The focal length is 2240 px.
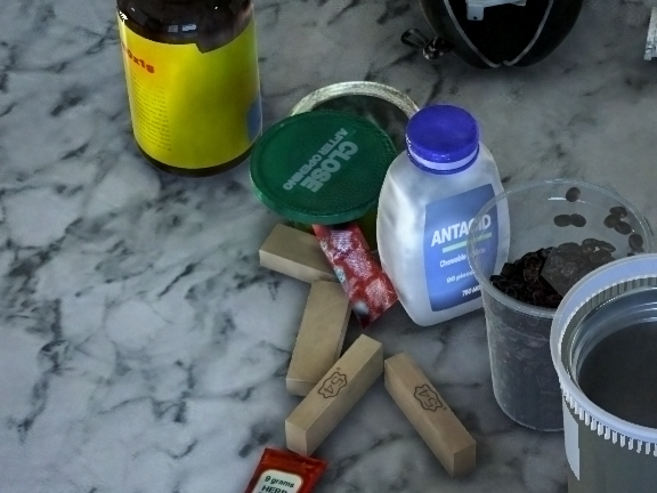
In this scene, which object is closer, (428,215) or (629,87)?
(428,215)

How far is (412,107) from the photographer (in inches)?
52.60

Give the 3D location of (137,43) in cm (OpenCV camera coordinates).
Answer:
(-11.2, -11.8, 131.1)

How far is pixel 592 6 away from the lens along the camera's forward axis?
148.0 centimetres

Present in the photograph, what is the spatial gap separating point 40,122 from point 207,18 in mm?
180

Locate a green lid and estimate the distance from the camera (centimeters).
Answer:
[301, 171], 129.3 centimeters

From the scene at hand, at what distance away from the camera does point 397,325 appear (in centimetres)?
130.1

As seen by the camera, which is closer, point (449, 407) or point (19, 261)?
point (449, 407)

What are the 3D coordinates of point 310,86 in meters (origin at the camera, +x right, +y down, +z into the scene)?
(-0.011, -0.103, 1.438)

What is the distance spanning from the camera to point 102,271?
133.7cm

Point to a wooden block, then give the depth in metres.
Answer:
(322, 310), 1.291 metres

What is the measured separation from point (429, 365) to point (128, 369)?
17.3 centimetres

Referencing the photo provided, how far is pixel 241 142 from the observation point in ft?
4.506

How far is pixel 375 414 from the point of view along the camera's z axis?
1.257 meters

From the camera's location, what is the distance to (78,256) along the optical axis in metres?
1.346

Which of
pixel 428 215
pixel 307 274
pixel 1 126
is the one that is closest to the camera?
pixel 428 215

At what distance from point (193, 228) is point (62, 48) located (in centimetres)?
18.8

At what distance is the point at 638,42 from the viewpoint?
1.455m

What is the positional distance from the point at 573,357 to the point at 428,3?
378 mm
